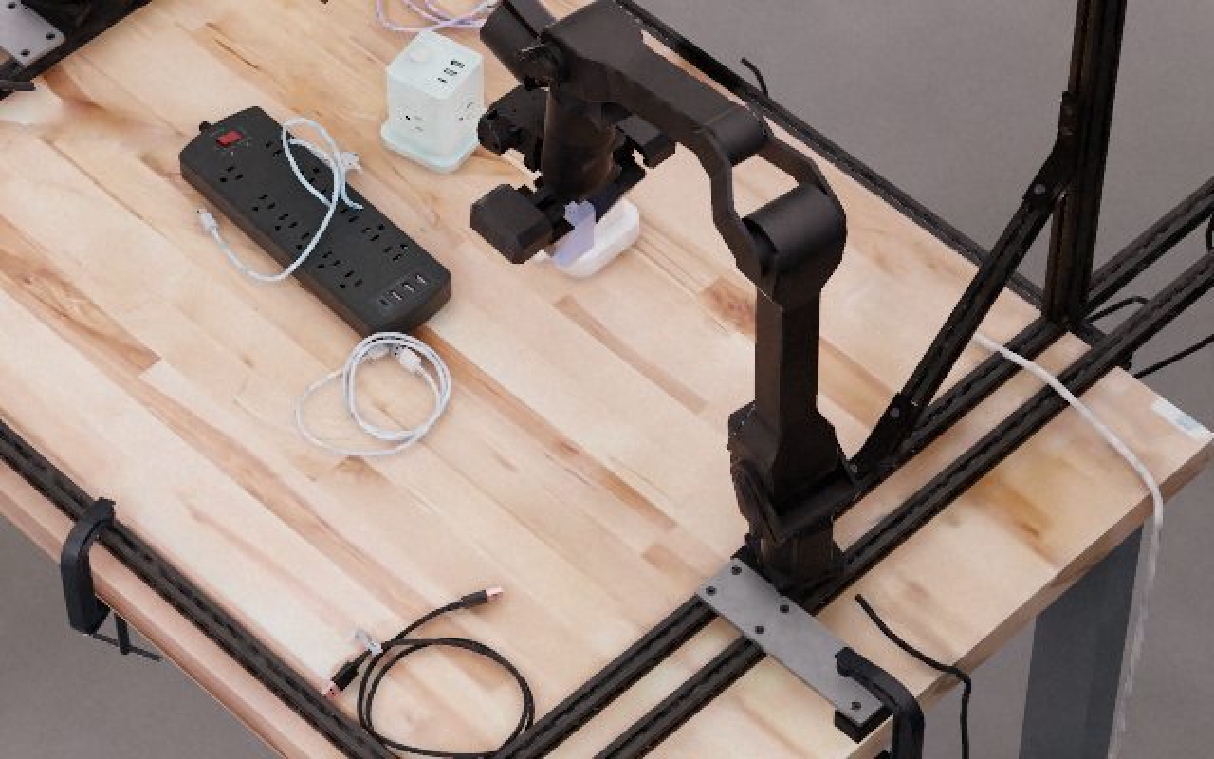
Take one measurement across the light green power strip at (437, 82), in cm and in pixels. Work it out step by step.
Real span ≈ 11.8 cm
Endpoints: (429, 168), (442, 36)
Span in pixels = sqrt((442 - 429)^2 + (168 - 36)^2) = 133 px
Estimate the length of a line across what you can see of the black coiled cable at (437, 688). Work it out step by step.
Real span ≈ 13.2 cm
Endpoints: (357, 712), (514, 666)
Span in pixels = sqrt((514 - 357)^2 + (712 - 666)^2) = 164 px
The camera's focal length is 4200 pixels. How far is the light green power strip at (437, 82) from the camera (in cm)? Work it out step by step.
Depth = focal length * real span / span in pixels = 4200 * 11.8 / 133 = 372.6 cm
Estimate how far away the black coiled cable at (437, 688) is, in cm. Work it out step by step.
Depth = focal length * real span / span in pixels = 4200 * 13.2 / 164 = 338.0 cm
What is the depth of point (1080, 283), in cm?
358.7
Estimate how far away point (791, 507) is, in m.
3.38
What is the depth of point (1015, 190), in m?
4.87
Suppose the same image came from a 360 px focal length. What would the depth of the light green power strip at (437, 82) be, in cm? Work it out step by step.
Depth = focal length * real span / span in pixels = 360 * 11.8 / 133 = 31.9 cm
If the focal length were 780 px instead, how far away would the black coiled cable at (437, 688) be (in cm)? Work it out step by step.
Depth = focal length * real span / span in pixels = 780 * 13.2 / 164 = 62.8 cm
